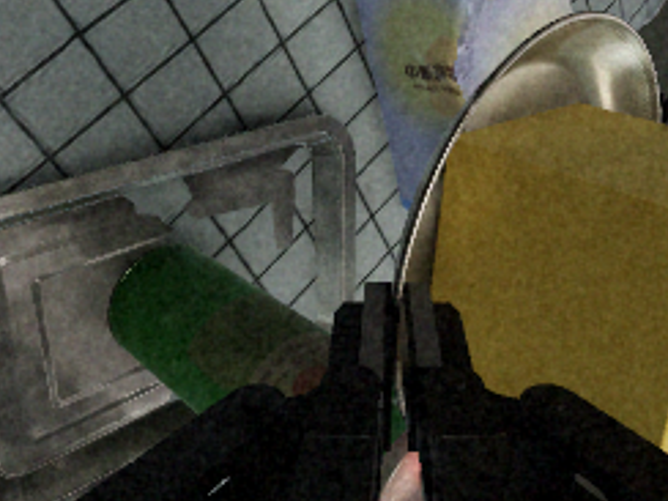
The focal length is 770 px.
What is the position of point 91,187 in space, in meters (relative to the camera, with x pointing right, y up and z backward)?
(-0.115, 0.031, -0.372)

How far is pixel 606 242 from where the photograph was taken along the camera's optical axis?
6.77 inches

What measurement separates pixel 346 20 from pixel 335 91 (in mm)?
44

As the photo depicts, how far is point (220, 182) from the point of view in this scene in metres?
0.442

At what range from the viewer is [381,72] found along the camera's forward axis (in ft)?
1.567

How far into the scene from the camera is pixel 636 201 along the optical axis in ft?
0.538

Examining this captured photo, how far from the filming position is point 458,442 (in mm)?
130

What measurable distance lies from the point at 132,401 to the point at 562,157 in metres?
0.338

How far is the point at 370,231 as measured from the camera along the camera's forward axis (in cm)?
54.4

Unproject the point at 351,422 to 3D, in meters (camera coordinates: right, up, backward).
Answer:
(0.004, -0.031, -0.143)

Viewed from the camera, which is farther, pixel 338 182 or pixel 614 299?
pixel 338 182

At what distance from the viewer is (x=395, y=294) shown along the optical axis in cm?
18.4

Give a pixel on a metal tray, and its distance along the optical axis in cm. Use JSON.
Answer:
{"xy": [12, 373], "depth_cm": 40.0}

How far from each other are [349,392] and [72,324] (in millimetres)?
296

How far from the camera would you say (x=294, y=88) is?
0.454 m

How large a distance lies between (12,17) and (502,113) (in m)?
0.232
